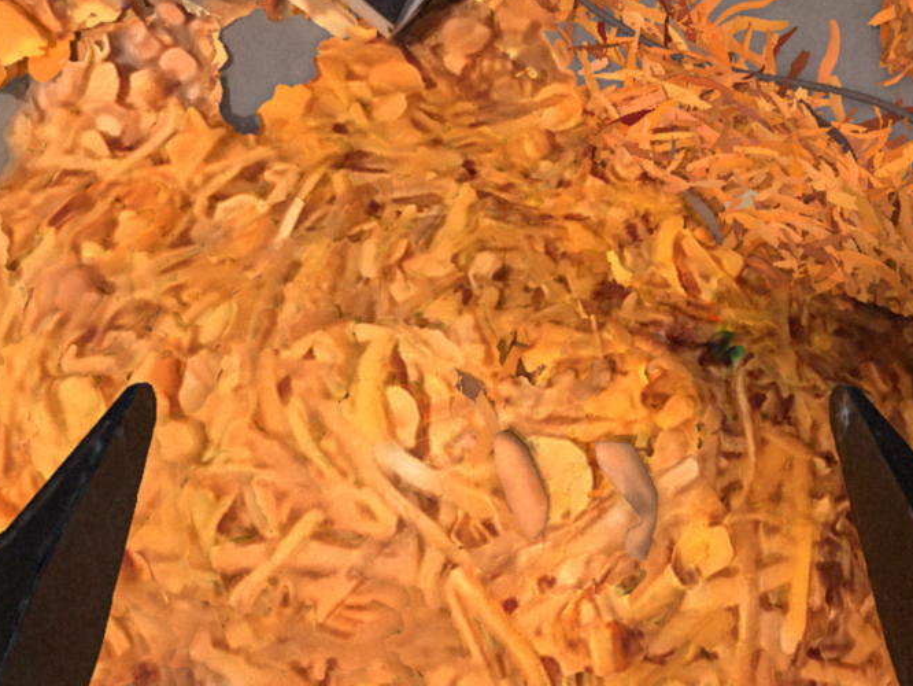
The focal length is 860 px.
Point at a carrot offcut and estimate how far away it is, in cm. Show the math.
Position in the image: (531, 487)
Edges: (502, 431), (540, 533)
Size in pixels = sqrt((540 - 502)^2 + (533 - 431)^2) = 109 px
Physical size ≈ 5.5 cm
Distance from the camera = focal length * physical size / size in pixels = 860 * 5.5 / 109 = 43.4 cm
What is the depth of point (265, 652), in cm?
49.4
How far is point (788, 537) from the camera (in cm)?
46.6
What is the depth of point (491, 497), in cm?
45.2
